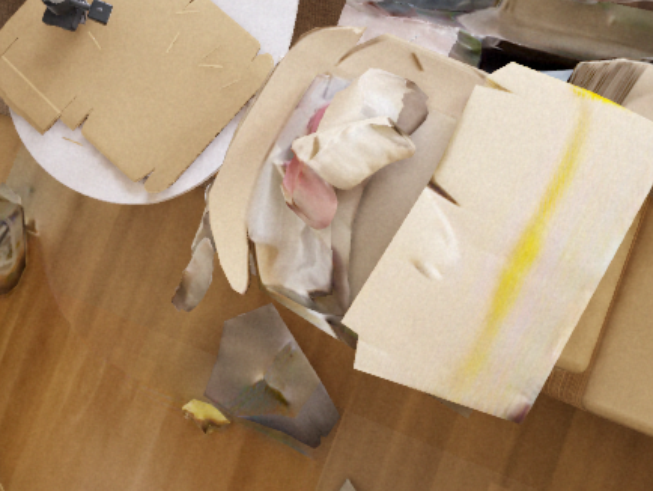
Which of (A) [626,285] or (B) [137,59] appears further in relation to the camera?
(B) [137,59]

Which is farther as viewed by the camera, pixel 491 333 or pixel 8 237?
pixel 8 237

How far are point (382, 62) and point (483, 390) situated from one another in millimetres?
560

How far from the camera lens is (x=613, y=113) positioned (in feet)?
4.109

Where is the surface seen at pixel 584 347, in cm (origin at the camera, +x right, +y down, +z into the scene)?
(41.6, 16.4, 137.6)

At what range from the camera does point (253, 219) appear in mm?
1390

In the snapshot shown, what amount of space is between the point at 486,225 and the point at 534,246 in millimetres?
75

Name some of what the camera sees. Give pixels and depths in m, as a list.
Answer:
- brown cardboard blank (131, 92): 1.756 m

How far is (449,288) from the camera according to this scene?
1.250m

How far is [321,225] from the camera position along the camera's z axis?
4.298ft

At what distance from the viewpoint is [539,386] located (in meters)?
1.217

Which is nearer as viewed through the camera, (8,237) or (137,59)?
(137,59)

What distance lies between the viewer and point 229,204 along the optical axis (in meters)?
1.399

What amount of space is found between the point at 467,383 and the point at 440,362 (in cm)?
4.8

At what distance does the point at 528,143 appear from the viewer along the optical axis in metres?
1.262

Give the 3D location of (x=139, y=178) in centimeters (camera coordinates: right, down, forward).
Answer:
(-39.4, -14.1, 173.1)

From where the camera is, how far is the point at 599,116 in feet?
4.115

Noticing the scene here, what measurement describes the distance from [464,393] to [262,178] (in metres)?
0.480
